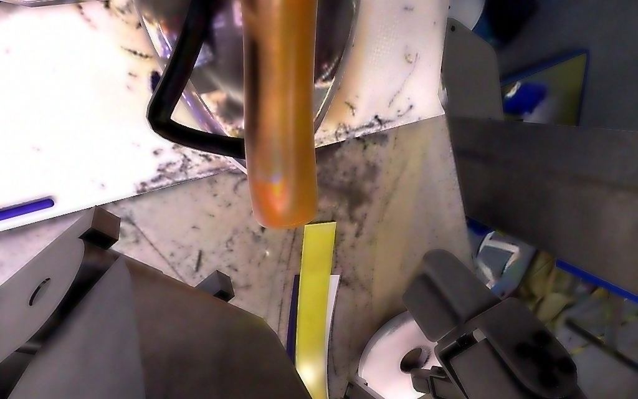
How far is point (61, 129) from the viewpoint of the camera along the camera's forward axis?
8.18 inches

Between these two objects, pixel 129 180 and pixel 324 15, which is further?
pixel 129 180

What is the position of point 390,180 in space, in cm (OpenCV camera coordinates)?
(7.4, -2.0, 31.8)

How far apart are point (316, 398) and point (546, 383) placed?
36.8cm

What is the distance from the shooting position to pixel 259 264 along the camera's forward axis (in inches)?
11.80

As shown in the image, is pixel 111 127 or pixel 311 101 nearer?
pixel 311 101

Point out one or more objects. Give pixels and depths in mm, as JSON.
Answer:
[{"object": "blue pen", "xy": [48, 203], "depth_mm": 216}, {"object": "yellow curved strip", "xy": [309, 351], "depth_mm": 351}, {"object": "silver iron", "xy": [240, 76], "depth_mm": 182}, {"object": "curved navy-edged white strip", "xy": [293, 310], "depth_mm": 327}]

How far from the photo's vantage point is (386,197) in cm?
32.3

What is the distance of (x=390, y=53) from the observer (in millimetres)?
264

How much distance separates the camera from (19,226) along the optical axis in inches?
8.94

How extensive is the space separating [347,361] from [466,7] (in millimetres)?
1236

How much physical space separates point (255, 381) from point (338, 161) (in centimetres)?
27.0

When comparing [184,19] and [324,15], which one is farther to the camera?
[324,15]

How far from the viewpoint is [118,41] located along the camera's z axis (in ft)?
0.659

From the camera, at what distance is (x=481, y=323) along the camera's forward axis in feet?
0.276

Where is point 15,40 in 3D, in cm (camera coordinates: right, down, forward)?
(-18.3, -9.6, 18.5)

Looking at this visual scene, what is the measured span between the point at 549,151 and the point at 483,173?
0.282 ft

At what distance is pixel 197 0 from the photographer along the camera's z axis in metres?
0.143
